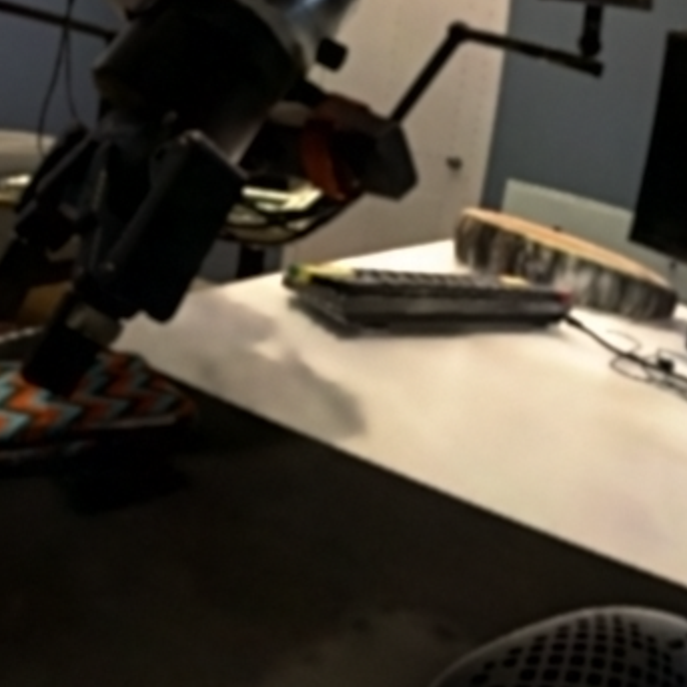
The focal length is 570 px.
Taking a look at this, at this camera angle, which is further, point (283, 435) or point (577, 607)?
point (283, 435)

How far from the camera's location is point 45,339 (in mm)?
174

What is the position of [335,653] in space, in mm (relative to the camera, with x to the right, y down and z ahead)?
(0, 85, 140)

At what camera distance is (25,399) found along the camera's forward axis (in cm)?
20.4

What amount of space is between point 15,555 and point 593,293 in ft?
2.410

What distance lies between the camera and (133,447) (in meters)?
0.216

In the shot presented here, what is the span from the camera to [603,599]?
179 mm

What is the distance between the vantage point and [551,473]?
0.899 feet

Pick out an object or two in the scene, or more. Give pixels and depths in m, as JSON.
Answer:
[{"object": "round wooden slab", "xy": [619, 289], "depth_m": 0.715}, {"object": "zigzag patterned pouch", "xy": [145, 405], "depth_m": 0.220}]

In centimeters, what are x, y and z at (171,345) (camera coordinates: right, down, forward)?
(-10.6, 0.1, 33.8)

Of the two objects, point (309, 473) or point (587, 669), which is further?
point (309, 473)

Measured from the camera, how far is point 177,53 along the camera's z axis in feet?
0.614

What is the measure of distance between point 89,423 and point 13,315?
0.090 m

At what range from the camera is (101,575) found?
0.146 m

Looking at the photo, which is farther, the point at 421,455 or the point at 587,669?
the point at 421,455

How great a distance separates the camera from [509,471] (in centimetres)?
26.9

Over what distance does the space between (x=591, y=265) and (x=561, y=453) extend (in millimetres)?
498

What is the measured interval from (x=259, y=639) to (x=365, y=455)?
0.126m
